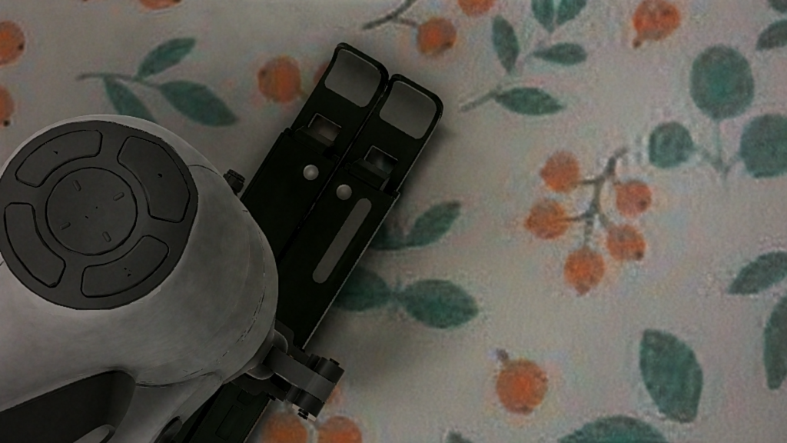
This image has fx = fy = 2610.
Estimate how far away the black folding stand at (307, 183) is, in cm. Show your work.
Actual size: about 6.4 cm
Edges: (265, 157), (378, 228)
Apparent size = sqrt((378 - 265)^2 + (228 - 157)^2) = 133 px
Depth = focal length * actual size / apparent size = 2610 * 6.4 / 133 = 125.6 cm
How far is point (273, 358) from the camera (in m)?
1.136
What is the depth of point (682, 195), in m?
1.250
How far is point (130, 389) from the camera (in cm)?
97.8
